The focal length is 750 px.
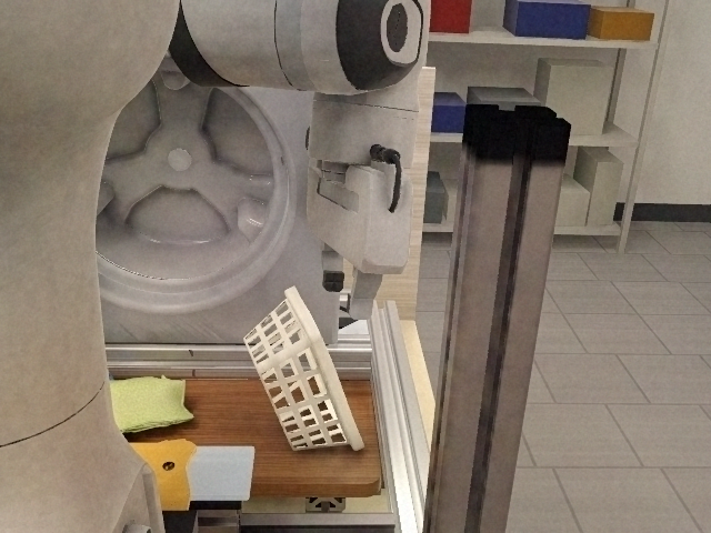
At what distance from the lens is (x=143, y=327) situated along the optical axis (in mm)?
809

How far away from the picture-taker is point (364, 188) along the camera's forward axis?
544mm

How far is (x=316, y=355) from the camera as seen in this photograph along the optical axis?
66.0cm

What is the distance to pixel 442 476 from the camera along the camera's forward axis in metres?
0.390

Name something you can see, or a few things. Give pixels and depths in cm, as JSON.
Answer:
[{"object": "white basket", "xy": [313, 350], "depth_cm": 65.6}, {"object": "green cloth", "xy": [151, 398], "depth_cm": 73.3}]

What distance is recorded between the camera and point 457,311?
356 mm

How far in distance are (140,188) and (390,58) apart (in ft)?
1.461

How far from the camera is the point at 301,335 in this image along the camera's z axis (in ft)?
2.474

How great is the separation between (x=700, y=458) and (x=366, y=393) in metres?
1.679

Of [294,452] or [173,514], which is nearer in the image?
[173,514]

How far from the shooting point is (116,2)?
218mm

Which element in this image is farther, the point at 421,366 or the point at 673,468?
the point at 673,468

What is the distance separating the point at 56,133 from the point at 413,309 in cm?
102.5

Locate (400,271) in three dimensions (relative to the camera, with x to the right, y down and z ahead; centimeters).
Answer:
(3.3, 0.4, 55.1)

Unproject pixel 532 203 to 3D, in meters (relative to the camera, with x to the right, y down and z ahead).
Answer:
(0.078, -0.028, 0.328)

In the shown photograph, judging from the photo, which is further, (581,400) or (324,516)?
(581,400)

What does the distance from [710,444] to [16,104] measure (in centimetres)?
233.9

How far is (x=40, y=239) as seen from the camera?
29.3 cm
